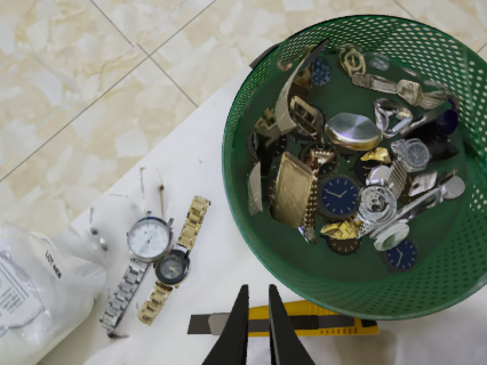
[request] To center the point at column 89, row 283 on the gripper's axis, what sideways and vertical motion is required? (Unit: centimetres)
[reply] The alignment correction needed for the point at column 89, row 283 in the tool frame is 14.9 centimetres to the left and 6.6 centimetres down.
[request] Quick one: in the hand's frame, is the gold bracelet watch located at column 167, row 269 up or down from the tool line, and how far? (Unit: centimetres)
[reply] The TCP, moving up or down in the gripper frame to center on the gold bracelet watch located at column 167, row 269, needs to go 5.7 centimetres down.
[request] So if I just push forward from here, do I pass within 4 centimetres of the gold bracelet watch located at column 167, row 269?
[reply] Nope
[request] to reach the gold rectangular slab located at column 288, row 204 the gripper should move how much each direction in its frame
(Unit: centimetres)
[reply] 2.3 centimetres to the right, 1.0 centimetres up and 6.7 centimetres forward, relative to the hand.
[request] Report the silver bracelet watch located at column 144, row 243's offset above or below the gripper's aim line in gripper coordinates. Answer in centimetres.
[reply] For the arm to point straight at the silver bracelet watch located at column 144, row 243, its up/down shift in the gripper's frame is 3.2 centimetres down.
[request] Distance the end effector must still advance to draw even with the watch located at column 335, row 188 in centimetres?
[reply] Around 9.1 centimetres to go.
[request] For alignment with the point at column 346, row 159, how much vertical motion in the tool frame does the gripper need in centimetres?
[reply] Roughly 2.5 centimetres up.
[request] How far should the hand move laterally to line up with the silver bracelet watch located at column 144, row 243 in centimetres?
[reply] It's 9.9 centimetres to the left.
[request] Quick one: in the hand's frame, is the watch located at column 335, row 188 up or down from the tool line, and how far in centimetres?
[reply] 1.0 centimetres up in the tool frame.
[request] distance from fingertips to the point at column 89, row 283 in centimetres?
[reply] Looks like 17.2 centimetres.
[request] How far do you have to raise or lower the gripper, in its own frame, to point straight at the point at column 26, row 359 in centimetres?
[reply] Move 9.1 centimetres down.
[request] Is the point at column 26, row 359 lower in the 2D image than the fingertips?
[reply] Yep.
